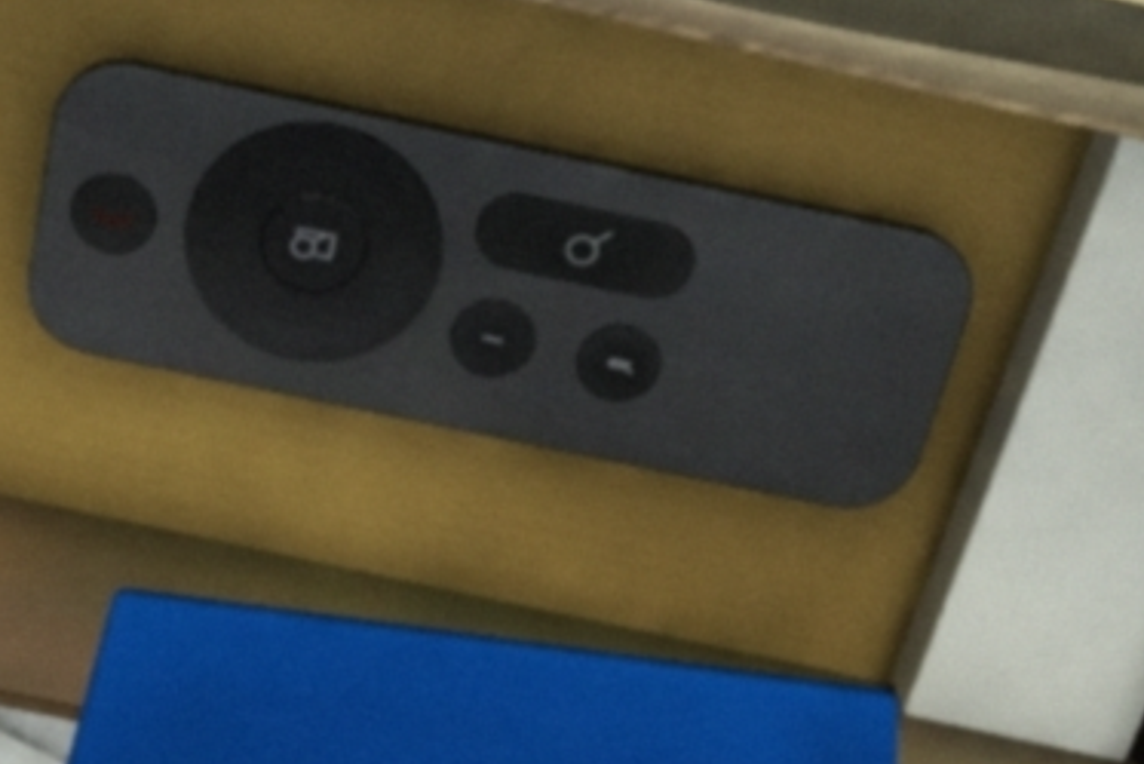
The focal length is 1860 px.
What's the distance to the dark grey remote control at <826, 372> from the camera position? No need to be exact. about 29cm
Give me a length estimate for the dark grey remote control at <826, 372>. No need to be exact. about 14cm
